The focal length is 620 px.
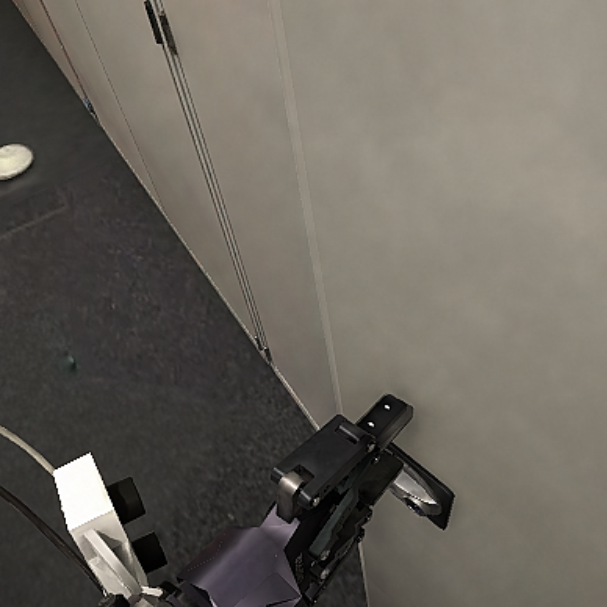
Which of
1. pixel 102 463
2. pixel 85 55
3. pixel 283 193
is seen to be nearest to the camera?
pixel 283 193

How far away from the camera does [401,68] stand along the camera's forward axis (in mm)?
200

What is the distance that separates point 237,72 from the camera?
0.74 m

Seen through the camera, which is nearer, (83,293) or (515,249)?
(515,249)

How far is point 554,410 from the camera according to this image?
0.873 feet

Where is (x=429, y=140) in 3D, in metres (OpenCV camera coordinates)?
(0.044, -0.057, 0.212)

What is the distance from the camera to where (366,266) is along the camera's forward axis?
0.31m

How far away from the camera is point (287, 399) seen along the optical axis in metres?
1.66

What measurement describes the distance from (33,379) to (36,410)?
0.342 feet

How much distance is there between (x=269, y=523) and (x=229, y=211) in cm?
91.7

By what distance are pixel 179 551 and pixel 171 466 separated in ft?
0.69

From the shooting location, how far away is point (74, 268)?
2.02 m

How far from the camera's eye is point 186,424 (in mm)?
1651

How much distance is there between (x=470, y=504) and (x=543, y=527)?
7.1cm

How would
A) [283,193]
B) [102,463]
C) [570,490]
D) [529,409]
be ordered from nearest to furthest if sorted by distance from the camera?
1. [529,409]
2. [570,490]
3. [283,193]
4. [102,463]

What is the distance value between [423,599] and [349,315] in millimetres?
557

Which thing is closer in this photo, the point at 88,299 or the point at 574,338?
the point at 574,338

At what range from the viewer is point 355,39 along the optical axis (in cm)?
20.7

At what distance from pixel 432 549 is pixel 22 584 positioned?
48.86 inches

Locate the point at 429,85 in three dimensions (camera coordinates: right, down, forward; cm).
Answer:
(4.0, -7.0, 19.6)

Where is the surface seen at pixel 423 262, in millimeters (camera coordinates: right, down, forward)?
(52, -18, 266)

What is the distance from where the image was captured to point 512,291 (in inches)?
9.19

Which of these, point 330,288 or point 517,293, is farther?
point 330,288
